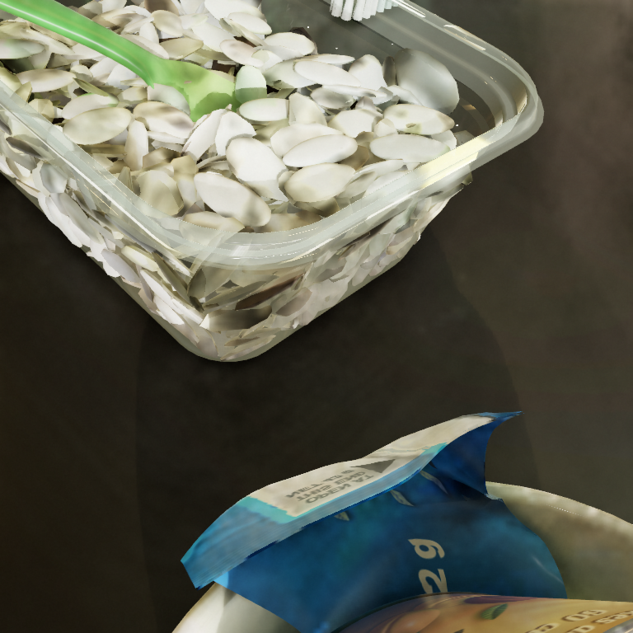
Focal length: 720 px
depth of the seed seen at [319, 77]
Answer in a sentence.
The distance from the camera to the seed seen at [319, 77] is 23.4 centimeters.
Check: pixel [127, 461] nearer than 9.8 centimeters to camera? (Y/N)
N
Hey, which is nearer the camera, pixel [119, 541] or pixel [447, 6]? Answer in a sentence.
In the depth comparison of pixel [119, 541] and pixel [447, 6], the closer one is pixel [119, 541].
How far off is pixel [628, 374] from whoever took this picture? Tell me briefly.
By my estimate, pixel [628, 374] is 23.5 centimeters from the camera.
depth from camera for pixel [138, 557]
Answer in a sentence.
In this image, the depth of pixel [138, 557] is roughly 17.1 centimeters.
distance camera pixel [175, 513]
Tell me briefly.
Looking through the camera, pixel [175, 513] is about 18.0 centimeters away.
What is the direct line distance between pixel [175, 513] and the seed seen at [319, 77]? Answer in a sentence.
Measured in 3D, the distance from pixel [175, 513] to the seed seen at [319, 77] is 14.3 centimeters.
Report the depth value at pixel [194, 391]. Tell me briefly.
Pixel [194, 391] lies at roughly 20.5 centimeters from the camera.
